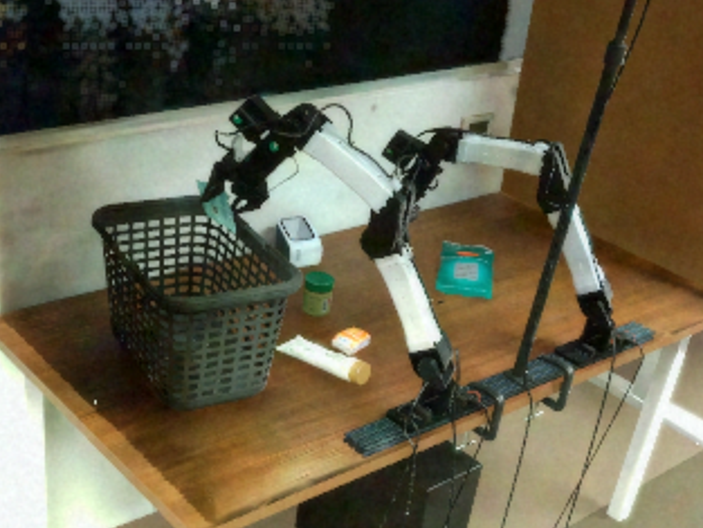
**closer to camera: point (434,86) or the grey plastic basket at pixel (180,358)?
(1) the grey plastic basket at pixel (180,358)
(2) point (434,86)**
(1) the grey plastic basket at pixel (180,358)

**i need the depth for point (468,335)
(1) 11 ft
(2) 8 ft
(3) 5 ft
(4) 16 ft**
(2) 8 ft

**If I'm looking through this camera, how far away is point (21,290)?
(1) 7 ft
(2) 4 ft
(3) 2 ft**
(1) 7 ft

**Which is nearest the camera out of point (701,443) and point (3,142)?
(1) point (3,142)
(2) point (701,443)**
(1) point (3,142)

